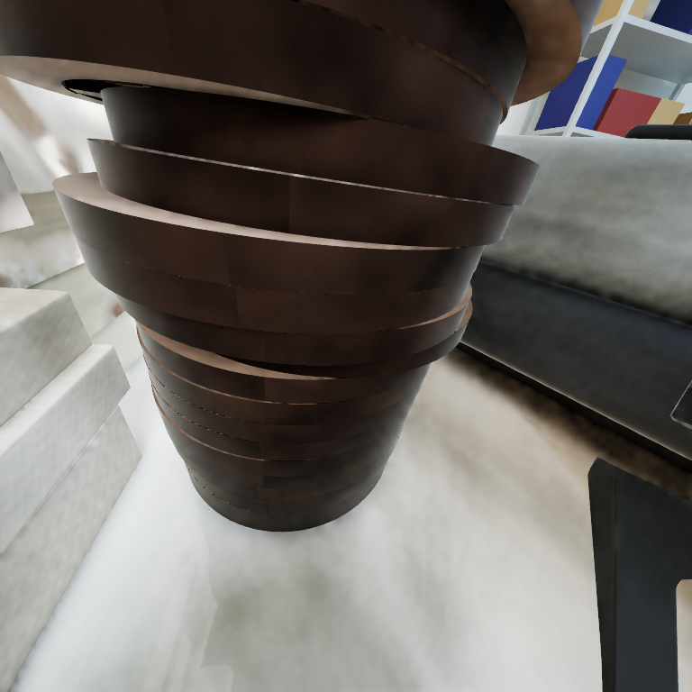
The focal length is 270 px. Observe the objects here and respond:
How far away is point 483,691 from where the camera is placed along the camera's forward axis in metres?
0.100

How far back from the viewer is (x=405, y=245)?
5.5 cm

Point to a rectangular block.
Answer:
[32, 474]

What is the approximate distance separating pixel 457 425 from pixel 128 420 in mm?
234

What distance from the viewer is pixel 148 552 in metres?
0.121

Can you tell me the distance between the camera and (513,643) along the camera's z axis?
0.368 ft

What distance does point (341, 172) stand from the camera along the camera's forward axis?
48 millimetres

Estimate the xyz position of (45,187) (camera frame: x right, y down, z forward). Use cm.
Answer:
(-13.0, -6.9, 11.6)

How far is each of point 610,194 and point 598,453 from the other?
183mm

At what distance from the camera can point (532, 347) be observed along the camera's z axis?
18.8 cm

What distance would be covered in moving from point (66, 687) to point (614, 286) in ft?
0.996

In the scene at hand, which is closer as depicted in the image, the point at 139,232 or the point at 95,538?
the point at 139,232

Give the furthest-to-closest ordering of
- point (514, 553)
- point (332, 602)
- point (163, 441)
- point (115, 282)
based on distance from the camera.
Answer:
point (163, 441)
point (514, 553)
point (332, 602)
point (115, 282)

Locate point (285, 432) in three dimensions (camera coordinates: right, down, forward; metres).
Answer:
(-0.020, 0.028, 0.086)

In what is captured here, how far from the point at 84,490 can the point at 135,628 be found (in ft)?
0.187

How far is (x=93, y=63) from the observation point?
3.8cm

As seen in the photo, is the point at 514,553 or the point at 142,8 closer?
the point at 142,8

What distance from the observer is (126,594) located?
10.9cm
